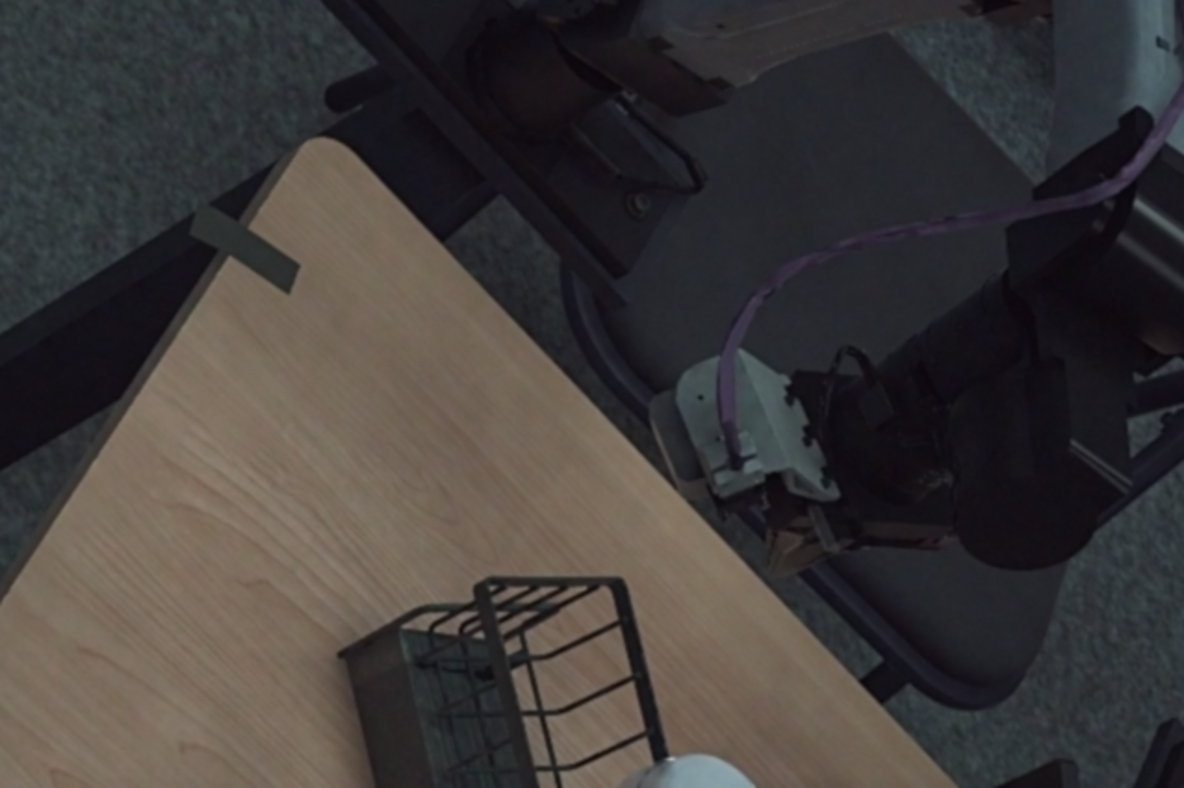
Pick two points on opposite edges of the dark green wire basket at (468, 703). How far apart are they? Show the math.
Real size ≈ 13.4 cm
Opposite edges: (360, 723), (643, 652)
Size in pixels = √((643 - 360)² + (723 - 652)²) = 292 px
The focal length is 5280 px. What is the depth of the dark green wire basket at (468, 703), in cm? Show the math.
Depth = focal length × real size / size in pixels = 5280 × 13.4 / 292 = 242.3 cm
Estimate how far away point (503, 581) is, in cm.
238.2
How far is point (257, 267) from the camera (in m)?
2.50
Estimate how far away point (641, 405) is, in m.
2.94
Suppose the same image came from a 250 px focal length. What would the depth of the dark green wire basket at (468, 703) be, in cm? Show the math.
Depth = focal length × real size / size in pixels = 250 × 13.4 / 292 = 11.5 cm
